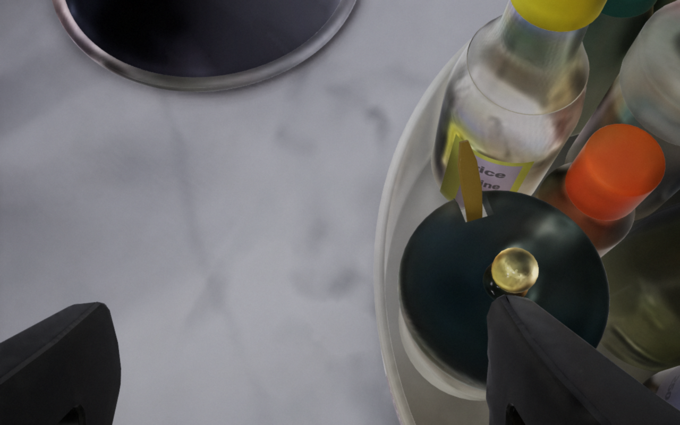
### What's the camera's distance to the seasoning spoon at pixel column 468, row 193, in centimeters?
The camera is 24.2 centimeters from the seasoning spoon at pixel column 468, row 193.

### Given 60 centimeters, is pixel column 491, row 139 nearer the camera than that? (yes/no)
Yes.

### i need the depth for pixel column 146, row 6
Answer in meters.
It's roughly 0.384 meters from the lens.

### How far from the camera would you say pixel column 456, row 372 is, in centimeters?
I'd estimate 22.5 centimeters.

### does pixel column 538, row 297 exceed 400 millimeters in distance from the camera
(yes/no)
No.

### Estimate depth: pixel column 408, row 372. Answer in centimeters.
30.1 centimeters.

